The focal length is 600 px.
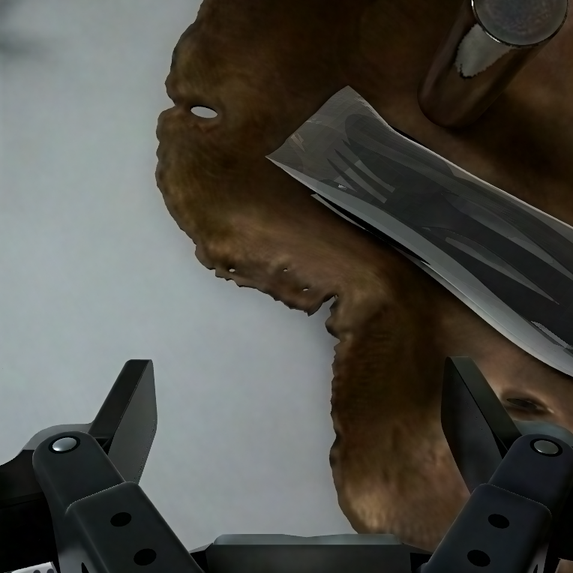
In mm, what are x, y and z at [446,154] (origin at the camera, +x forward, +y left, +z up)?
(282, -75, 62)

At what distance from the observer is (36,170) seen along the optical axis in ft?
0.94

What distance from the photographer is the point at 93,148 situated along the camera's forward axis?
28.8 centimetres

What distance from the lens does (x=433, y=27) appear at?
11.32 inches

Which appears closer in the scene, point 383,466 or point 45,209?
point 383,466

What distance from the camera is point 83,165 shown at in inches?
11.27

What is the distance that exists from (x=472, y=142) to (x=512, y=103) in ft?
0.09

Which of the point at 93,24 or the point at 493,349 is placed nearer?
the point at 493,349

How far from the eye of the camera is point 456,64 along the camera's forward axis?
0.760ft

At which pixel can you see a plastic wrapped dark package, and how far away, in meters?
(499,243), 0.221 meters

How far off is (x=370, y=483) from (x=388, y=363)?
4.4cm

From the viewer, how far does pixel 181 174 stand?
0.24 m

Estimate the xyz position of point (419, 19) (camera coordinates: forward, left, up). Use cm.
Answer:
(28.6, -6.3, 12.7)

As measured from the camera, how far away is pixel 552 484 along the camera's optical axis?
104 millimetres

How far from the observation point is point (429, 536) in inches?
8.10

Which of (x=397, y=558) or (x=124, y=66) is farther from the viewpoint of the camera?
(x=124, y=66)

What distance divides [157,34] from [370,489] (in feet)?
0.77

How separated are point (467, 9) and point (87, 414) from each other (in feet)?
0.72

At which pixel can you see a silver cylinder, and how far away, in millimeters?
(505, 37), 203 millimeters
